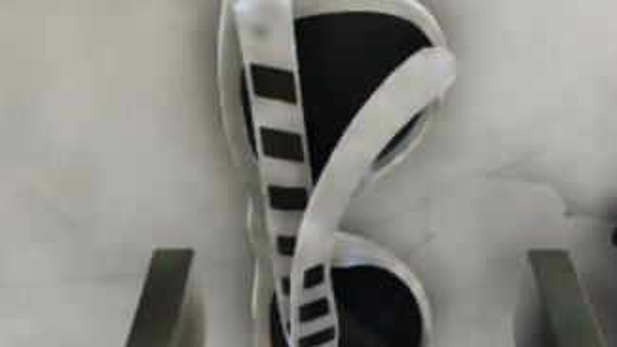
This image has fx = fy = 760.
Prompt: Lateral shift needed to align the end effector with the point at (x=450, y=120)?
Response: 20mm to the right.

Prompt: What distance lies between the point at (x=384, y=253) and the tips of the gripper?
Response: About 32mm.

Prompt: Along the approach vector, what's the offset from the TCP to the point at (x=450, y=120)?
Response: About 30mm.

